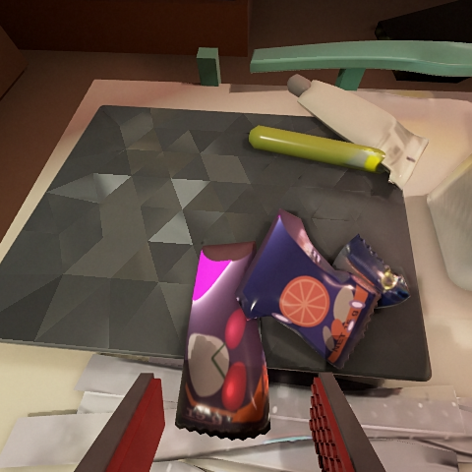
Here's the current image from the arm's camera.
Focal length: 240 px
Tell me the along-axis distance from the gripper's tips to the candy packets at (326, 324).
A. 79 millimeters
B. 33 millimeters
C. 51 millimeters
B.
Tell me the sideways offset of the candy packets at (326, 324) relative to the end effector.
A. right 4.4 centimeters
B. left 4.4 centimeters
A.
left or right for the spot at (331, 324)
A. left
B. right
B.
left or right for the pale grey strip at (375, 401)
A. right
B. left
A.
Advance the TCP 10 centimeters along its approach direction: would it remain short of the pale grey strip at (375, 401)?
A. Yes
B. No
B.
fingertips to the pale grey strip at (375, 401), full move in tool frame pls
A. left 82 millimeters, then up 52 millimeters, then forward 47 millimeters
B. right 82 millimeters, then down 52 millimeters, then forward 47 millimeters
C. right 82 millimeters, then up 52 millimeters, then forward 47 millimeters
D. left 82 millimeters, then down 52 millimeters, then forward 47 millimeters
B.
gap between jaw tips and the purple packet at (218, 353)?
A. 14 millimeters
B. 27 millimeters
B.
